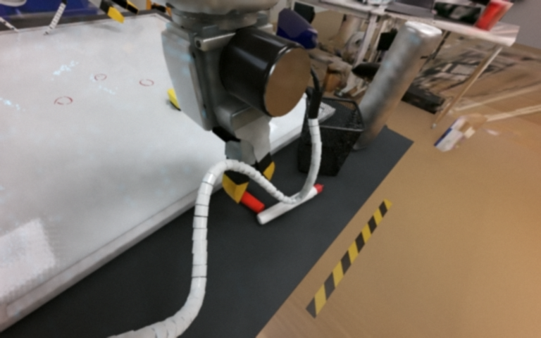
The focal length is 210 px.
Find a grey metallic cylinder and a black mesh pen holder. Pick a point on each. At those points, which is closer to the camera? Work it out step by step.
Grey metallic cylinder: at (402, 58), depth ≈ 28.1 cm
Black mesh pen holder: at (332, 171), depth ≈ 36.5 cm
Depths: 28.1 < 36.5
Closer to the camera: grey metallic cylinder
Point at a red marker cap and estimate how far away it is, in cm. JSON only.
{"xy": [256, 206], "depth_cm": 29.2}
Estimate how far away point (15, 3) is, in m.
0.609
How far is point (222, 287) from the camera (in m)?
0.236
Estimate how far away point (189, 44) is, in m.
0.140
